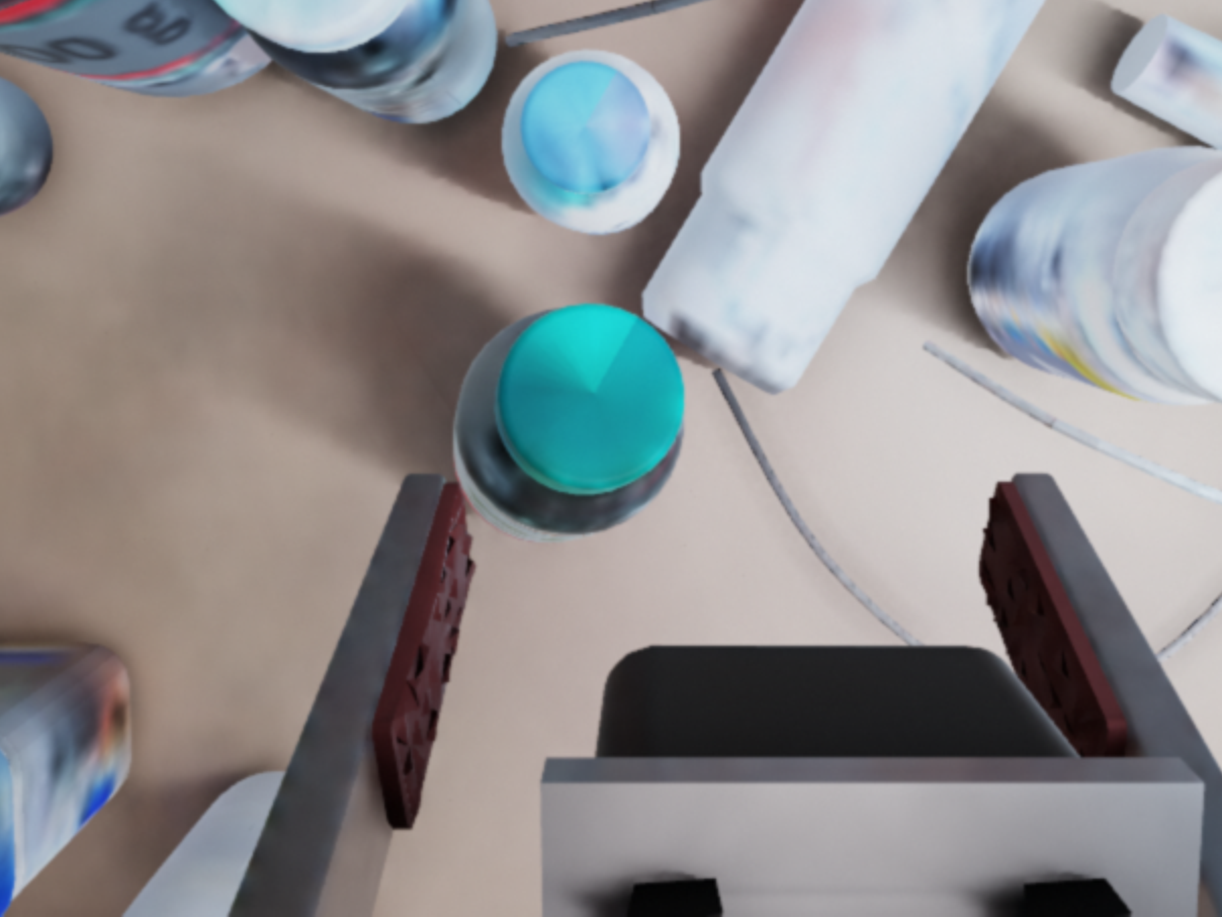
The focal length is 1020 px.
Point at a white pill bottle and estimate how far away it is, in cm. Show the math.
Location: (1016, 278)
Opposite edges: (1086, 384), (1105, 160)
Size in the image = sqrt((1105 - 1086)^2 + (384 - 160)^2) = 225 px
Actual size ≈ 5.3 cm
Distance from the camera = focal length * actual size / size in the image = 1020 * 5.3 / 225 = 24.0 cm
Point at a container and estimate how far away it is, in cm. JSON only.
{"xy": [88, 747], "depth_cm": 28.0}
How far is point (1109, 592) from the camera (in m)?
0.117
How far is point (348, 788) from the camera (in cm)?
9.5
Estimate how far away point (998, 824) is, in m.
0.042
